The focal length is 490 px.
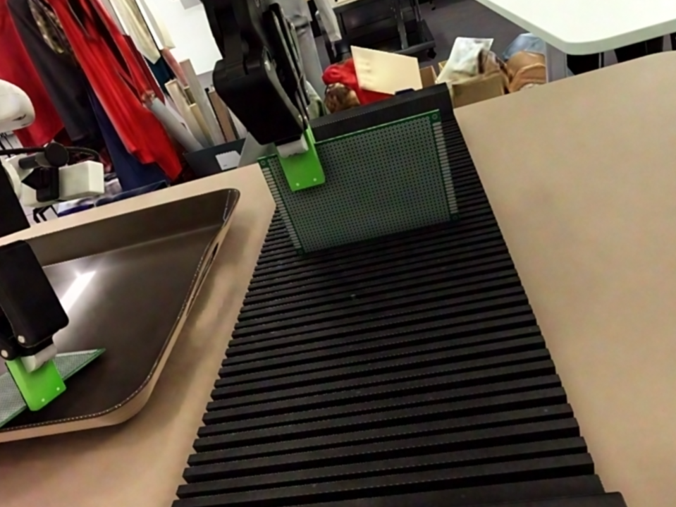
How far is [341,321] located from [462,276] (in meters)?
0.077

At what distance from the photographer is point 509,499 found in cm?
17.7

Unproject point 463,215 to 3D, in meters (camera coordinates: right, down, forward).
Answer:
(0.088, -0.027, 0.340)

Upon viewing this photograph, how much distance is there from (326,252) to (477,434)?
0.599 feet

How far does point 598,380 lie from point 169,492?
0.224m

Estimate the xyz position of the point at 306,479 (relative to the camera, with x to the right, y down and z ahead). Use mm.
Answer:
(-13, 97, 209)

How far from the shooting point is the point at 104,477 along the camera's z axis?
0.277m

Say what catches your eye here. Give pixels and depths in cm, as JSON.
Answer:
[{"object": "green pcb", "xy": [373, 179], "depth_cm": 32.4}]

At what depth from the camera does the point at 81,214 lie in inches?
26.55

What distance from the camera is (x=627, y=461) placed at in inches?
7.87

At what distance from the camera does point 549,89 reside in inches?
21.42

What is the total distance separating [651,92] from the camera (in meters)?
0.465

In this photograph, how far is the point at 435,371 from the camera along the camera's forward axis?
0.772 feet

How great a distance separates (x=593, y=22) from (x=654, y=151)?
43.1 centimetres

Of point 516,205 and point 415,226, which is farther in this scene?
point 516,205

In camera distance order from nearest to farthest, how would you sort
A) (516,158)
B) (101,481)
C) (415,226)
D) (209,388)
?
(101,481) < (209,388) < (415,226) < (516,158)

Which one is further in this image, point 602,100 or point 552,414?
point 602,100

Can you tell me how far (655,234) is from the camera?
30.5 centimetres
